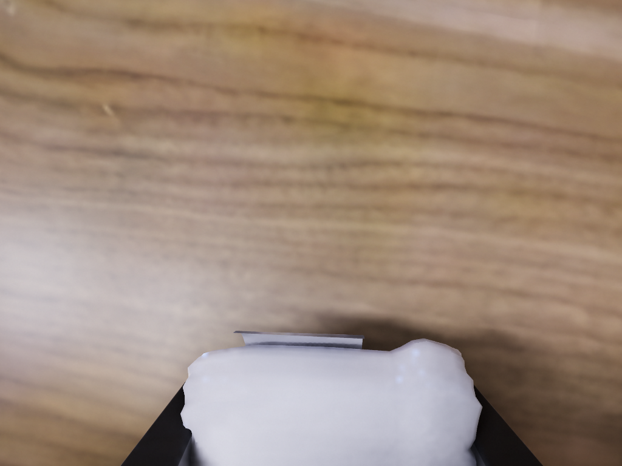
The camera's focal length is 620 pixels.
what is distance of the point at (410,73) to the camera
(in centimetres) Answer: approx. 17.1cm
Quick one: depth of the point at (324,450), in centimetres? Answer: approx. 11.3cm
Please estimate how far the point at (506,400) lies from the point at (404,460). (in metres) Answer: approx. 0.062m
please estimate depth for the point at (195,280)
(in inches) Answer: approx. 6.6in
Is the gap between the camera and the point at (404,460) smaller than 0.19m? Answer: yes
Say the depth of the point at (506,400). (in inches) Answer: approx. 6.5in
